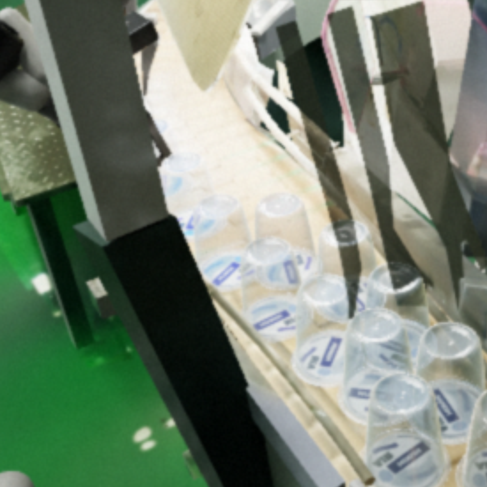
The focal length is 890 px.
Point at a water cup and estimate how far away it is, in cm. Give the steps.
Location: (417, 461)
Edge pixels: (365, 447), (440, 428)
Apparent size = √((440 - 365)² + (447 - 428)²) = 77 px
Actual size ≈ 5.7 cm
Depth = focal length × actual size / apparent size = 890 × 5.7 / 77 = 65.9 cm
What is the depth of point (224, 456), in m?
0.74
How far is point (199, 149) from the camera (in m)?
1.06
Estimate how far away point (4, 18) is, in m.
0.84
